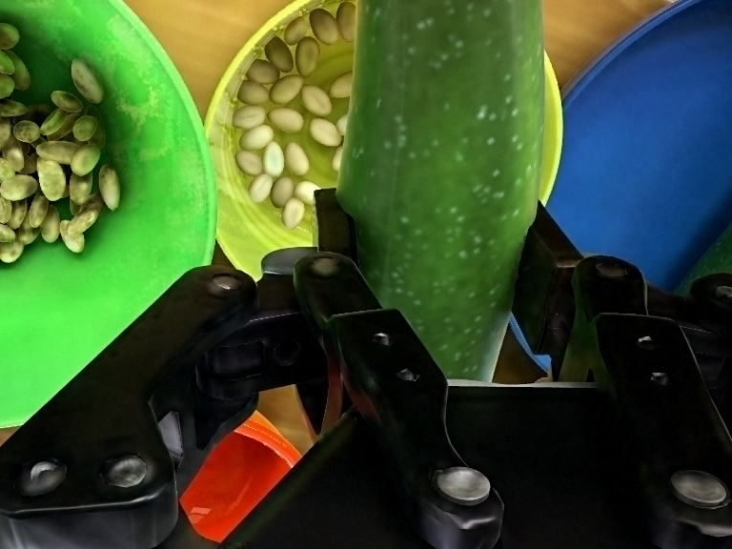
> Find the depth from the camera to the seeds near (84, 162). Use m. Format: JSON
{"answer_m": 0.239}
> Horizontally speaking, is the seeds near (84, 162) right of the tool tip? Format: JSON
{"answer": false}
